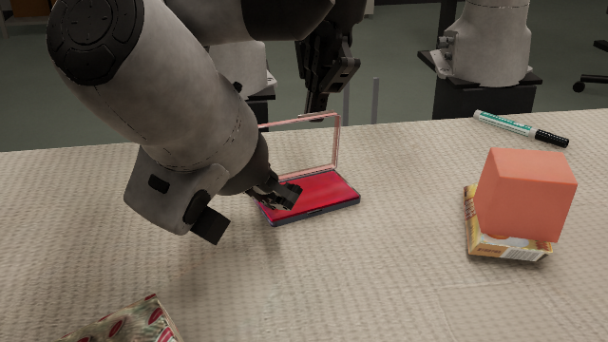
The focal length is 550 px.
Distance between the black marker cap at (541, 135) and the spot at pixel (124, 96) please
No need to be exact. Use a full sentence. -> The straight-line distance between the black marker cap at (541, 135) and the spot at pixel (124, 96) is 65cm.
Distance between the salmon pink cube at (520, 183) and the spot at pixel (257, 146) please
No need to be exact. Use a full sentence. -> The straight-line distance between the salmon pink cube at (520, 183) and the spot at pixel (257, 146) is 26cm.
Distance between the yellow snack box at (494, 243) and the spot at pixel (249, 120) please
No need to be exact. Use a full sentence. -> The straight-line distance between the yellow snack box at (494, 243) and the spot at pixel (249, 120) is 28cm.
